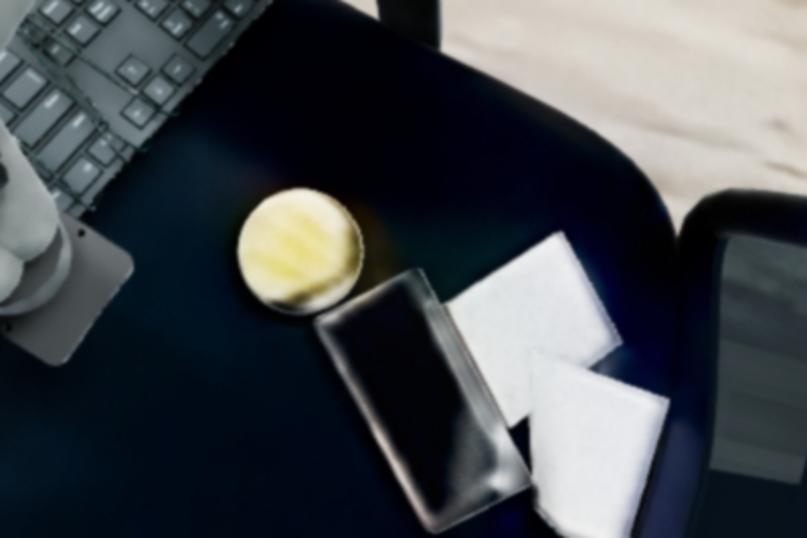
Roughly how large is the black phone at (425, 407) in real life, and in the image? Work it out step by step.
Real size ≈ 16.0 cm
Endpoints: (364, 293), (481, 510)
Size in the image = √((481 - 364)² + (510 - 293)²) = 247 px
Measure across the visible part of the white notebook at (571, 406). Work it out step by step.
Real size ≈ 18.3 cm
Endpoints: (488, 275), (636, 509)
Size in the image = √((636 - 488)² + (509 - 275)²) = 277 px
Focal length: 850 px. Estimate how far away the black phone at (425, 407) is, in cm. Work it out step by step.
Distance from the camera = focal length · real size / size in the image = 850 · 16.0 / 247 = 55.1 cm
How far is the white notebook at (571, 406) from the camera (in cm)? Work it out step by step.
Distance from the camera = focal length · real size / size in the image = 850 · 18.3 / 277 = 56.2 cm
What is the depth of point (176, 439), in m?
0.526
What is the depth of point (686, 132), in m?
1.221
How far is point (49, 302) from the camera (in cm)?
41.8
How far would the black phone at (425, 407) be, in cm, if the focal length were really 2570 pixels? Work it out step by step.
Distance from the camera = focal length · real size / size in the image = 2570 · 16.0 / 247 = 166.5 cm
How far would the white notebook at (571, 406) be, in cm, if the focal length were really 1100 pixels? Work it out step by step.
Distance from the camera = focal length · real size / size in the image = 1100 · 18.3 / 277 = 72.7 cm
